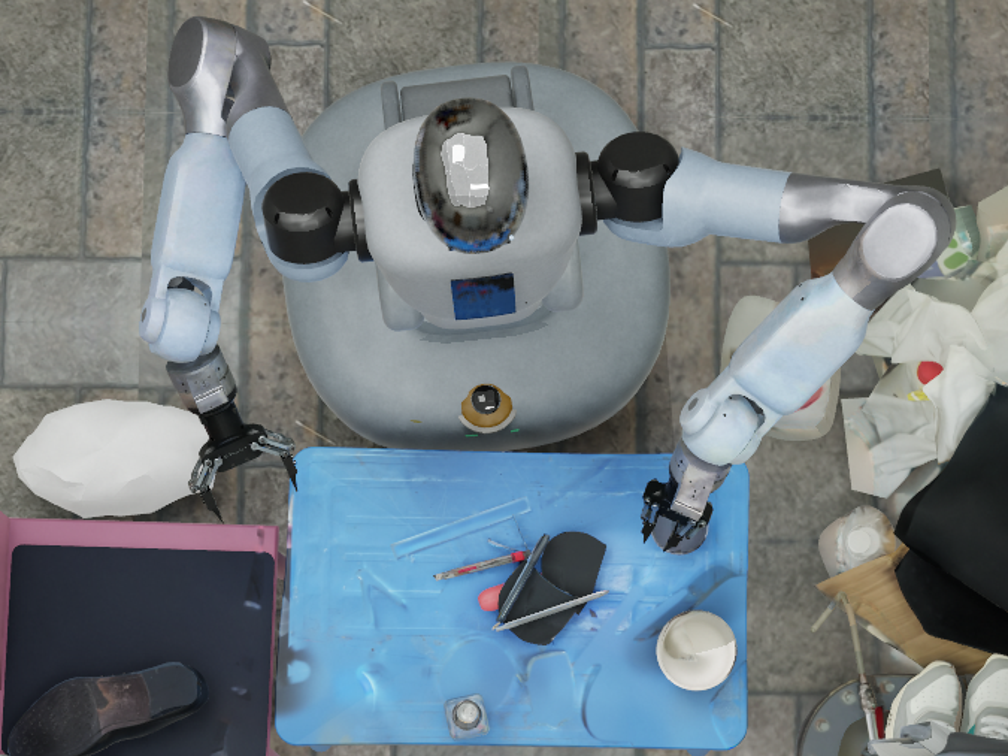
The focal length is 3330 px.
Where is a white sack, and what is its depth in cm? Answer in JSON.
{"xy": [127, 447], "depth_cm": 485.2}
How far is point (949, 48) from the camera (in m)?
5.17
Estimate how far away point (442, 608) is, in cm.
455.5
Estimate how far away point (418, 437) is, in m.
4.83
